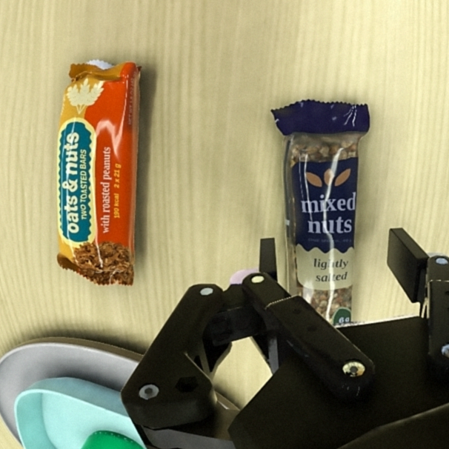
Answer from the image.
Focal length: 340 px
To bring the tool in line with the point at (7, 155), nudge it left.
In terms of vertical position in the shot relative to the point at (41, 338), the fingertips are further up.
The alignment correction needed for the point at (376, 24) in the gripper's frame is 1.0 inches right and 4.5 inches up.
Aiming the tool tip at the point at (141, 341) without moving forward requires 4.6 inches left and 3.0 inches down.
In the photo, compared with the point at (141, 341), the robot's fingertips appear higher.
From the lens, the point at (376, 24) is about 6.1 inches away.
